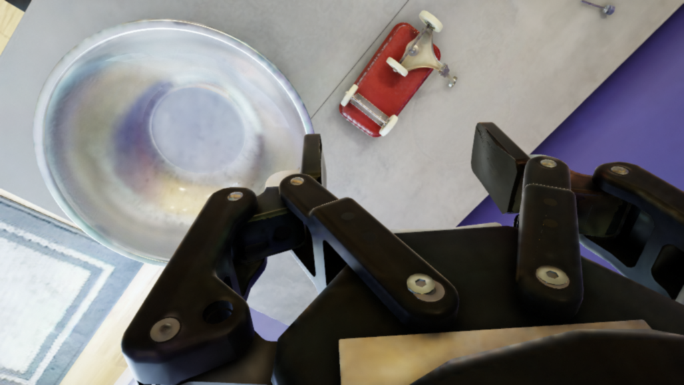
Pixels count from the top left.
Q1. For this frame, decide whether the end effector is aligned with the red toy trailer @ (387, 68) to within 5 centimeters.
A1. yep

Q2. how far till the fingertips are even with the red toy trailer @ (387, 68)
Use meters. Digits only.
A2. 0.193

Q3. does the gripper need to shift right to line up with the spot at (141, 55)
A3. nope

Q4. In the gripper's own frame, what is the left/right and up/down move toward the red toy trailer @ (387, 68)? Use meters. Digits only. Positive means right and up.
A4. +0.026, -0.012

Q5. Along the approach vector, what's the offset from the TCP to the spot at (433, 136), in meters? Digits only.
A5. 0.221

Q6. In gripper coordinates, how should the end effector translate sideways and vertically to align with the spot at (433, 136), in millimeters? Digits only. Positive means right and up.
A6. +85, -89

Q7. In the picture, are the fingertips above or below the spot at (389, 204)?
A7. above

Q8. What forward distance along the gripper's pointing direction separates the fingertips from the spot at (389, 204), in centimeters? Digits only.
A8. 21.0

